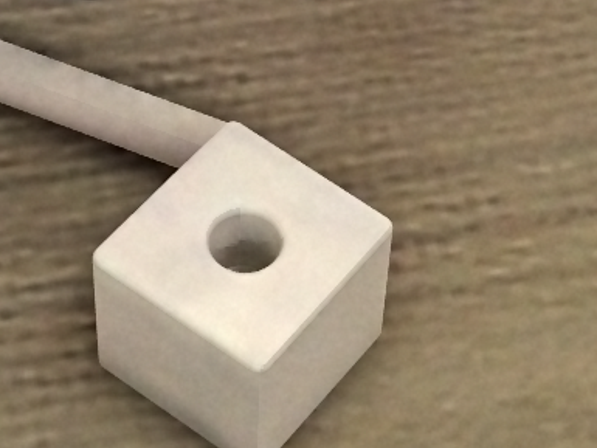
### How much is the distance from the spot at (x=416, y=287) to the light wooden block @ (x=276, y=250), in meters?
about 0.032 metres

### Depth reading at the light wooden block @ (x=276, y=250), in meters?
about 0.346 metres

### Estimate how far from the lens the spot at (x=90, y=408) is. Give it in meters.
about 0.358 metres

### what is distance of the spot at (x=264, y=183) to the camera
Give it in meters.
about 0.345 metres

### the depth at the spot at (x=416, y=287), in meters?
about 0.371 metres

